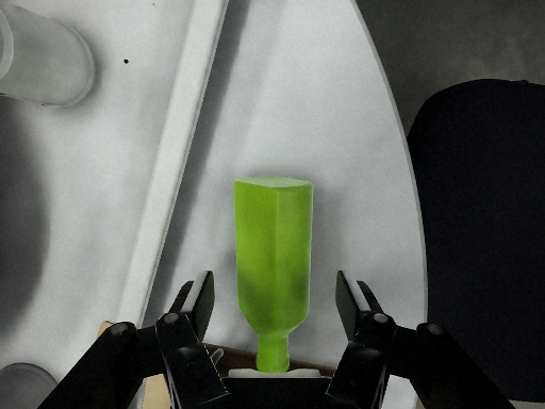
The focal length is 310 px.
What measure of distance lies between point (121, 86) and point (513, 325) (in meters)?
0.653

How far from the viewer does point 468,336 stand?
1.701 ft

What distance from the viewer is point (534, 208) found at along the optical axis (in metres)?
0.470

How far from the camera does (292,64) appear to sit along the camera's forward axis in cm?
17.4

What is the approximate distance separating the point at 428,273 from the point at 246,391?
478 mm

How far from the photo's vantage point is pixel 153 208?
6.40 inches

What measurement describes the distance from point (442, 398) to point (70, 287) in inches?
8.32

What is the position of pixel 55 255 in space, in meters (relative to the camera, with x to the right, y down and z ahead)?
(-0.137, 0.032, 0.195)

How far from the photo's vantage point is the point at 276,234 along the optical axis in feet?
0.500

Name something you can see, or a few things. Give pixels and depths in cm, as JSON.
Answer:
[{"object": "small green bottle", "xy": [264, 208], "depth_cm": 15.5}]

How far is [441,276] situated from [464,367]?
45.1 centimetres

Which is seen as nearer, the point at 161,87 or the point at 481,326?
the point at 161,87

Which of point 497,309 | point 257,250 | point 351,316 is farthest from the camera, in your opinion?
point 497,309

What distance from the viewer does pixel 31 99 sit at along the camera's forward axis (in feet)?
0.492

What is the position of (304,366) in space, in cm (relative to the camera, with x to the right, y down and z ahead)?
(2.3, 11.3, 21.4)

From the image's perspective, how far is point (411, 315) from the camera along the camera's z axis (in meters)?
0.211

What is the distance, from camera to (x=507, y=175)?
0.456 m

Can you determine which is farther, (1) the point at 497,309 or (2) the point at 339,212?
(1) the point at 497,309
